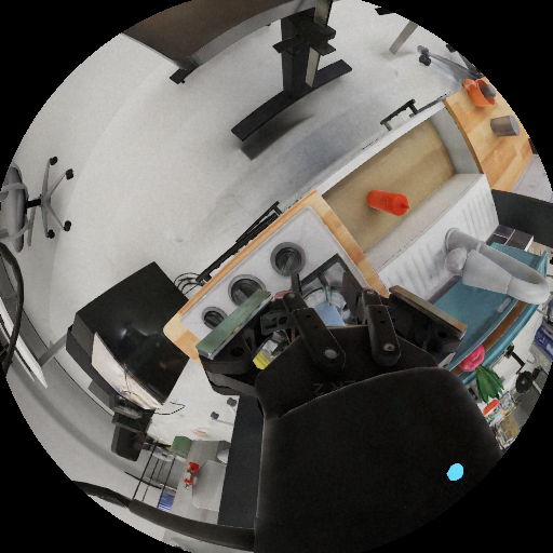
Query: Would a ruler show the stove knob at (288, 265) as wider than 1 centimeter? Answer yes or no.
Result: yes
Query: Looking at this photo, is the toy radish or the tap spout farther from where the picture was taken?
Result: toy radish
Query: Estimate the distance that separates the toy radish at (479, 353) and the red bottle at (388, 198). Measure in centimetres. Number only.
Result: 25.8
